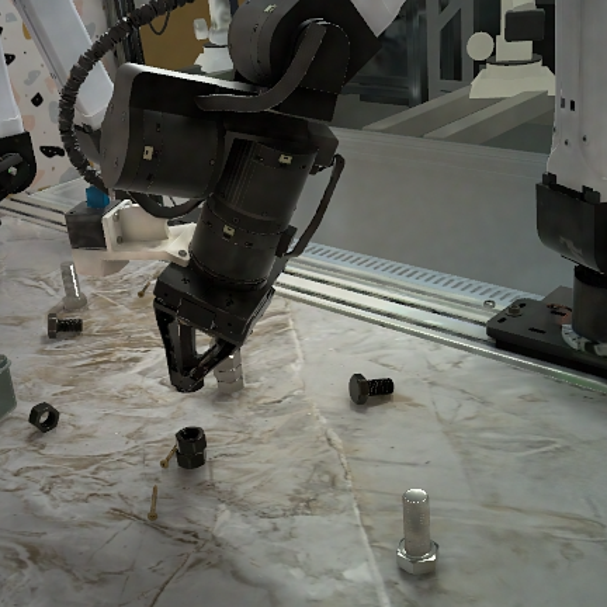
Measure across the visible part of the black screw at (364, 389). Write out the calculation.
Actual size ≈ 3.7 cm
Edges: (348, 389), (394, 389)
Apparent size = 394 - 348 = 46 px
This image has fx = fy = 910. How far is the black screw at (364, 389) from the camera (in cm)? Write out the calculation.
Depth = focal length · actual size / apparent size = 910 · 3.7 / 46 = 73.2 cm
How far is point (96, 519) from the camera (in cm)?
63.0
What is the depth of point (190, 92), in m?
0.52
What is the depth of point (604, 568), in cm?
54.2
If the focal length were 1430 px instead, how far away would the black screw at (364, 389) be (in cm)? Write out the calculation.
Depth = focal length · actual size / apparent size = 1430 · 3.7 / 46 = 115.0 cm
